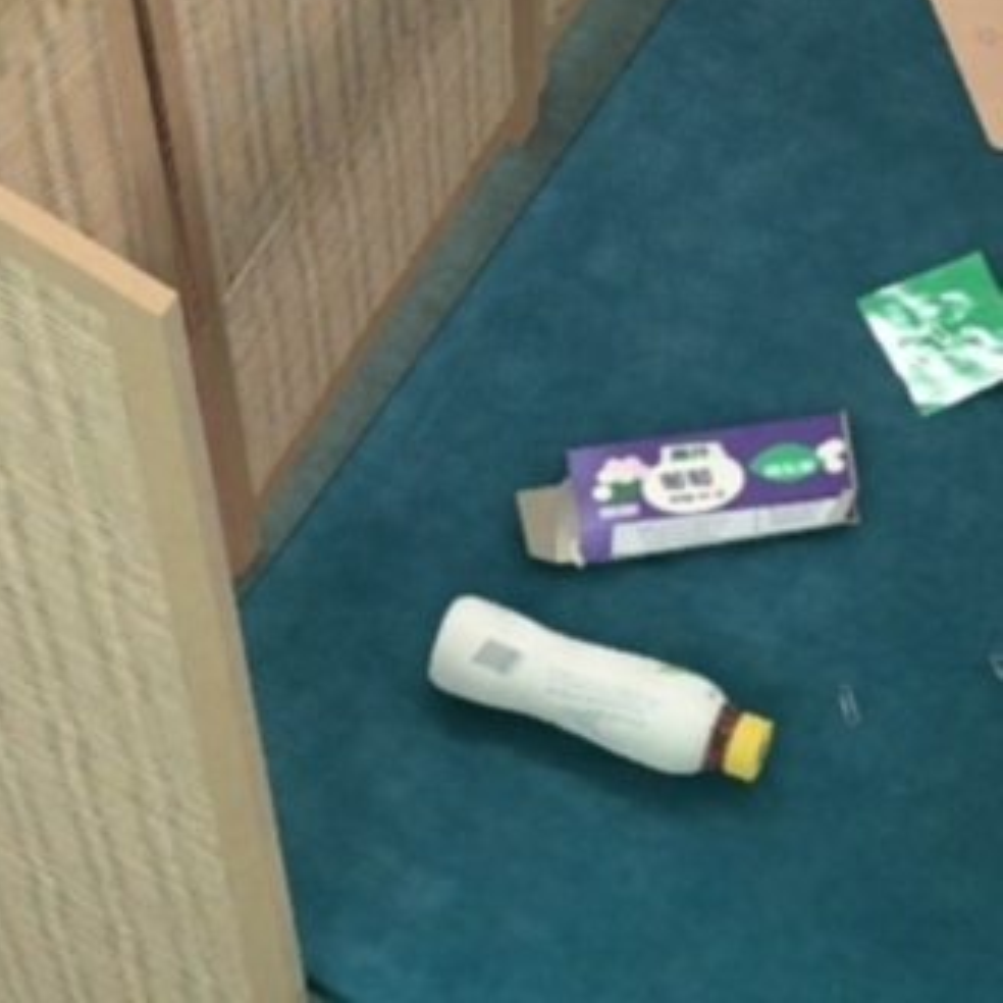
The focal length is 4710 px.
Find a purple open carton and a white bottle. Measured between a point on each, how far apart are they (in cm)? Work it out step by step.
Purple open carton: pixel (811, 490), depth ≈ 305.2 cm
White bottle: pixel (551, 668), depth ≈ 297.5 cm
Difference across the image ≈ 20.9 cm
Depth difference = 305.2 - 297.5 = 7.7 cm
Straight-line distance = sqrt(difference across the image^2 + depth difference^2) = sqrt(20.9^2 + 7.7^2) = 22.3 cm
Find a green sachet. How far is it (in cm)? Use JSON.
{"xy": [958, 325], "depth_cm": 311.1}
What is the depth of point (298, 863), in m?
3.001
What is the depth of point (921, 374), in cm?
310.3
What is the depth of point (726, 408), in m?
3.112
